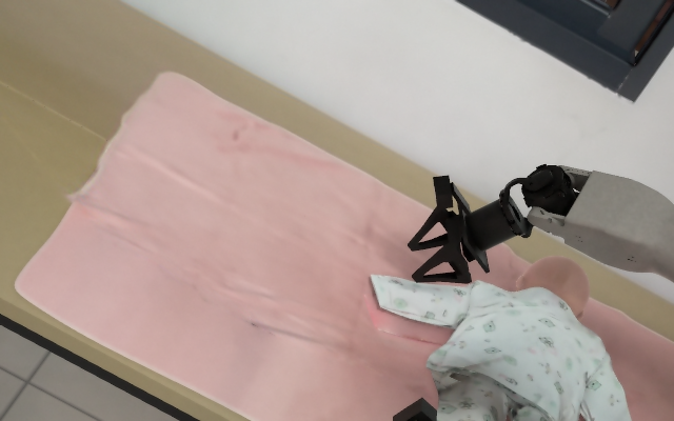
For this image, determine the depth of the white patterned baby clothes at [493, 340].
1.76m
Which of these two is further from the camera: the spot at pixel [407, 349], the spot at pixel [291, 144]?
the spot at pixel [291, 144]
How far apart are the white patterned baby clothes at [493, 340] and the spot at pixel [325, 199] in real space, point to point?
0.36m
